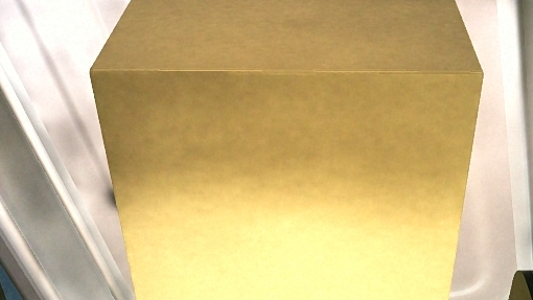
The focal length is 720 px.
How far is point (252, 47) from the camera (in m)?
0.132
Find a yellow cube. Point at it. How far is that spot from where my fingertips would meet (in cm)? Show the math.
Where the fingertips would meet: pixel (259, 283), depth ≈ 12.7 cm
Yellow cube: pixel (324, 216), depth ≈ 14.3 cm
Forward = object depth − fingertip depth = 14.3 − 12.7 = 1.6 cm
Right of the fingertips ≈ 1.2 cm
Down from the fingertips ≈ -1.2 cm
Distance = √(forward² + right² + down²) = √(1.6² + 1.2² + (-1.2)²) = 2.3 cm
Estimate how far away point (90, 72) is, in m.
0.125
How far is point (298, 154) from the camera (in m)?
0.134
